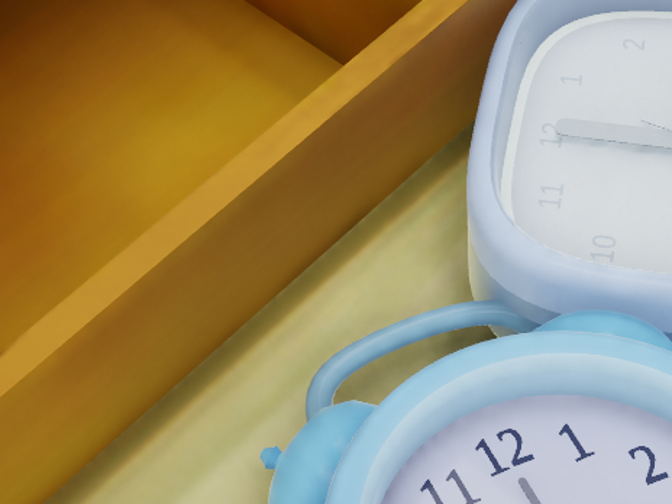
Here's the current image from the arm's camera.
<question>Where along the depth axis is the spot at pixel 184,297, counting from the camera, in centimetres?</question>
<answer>Roughly 34 centimetres.</answer>
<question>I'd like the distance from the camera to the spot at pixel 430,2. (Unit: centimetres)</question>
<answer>The camera is 37 centimetres from the spot at pixel 430,2.</answer>
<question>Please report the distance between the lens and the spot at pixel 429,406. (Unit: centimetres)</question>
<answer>It's 31 centimetres away.</answer>
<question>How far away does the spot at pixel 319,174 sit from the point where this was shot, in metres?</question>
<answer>Its depth is about 0.36 metres.</answer>
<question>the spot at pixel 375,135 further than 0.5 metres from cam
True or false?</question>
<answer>false</answer>
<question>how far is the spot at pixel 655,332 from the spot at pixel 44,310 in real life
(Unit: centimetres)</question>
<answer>Roughly 12 centimetres in a straight line.</answer>
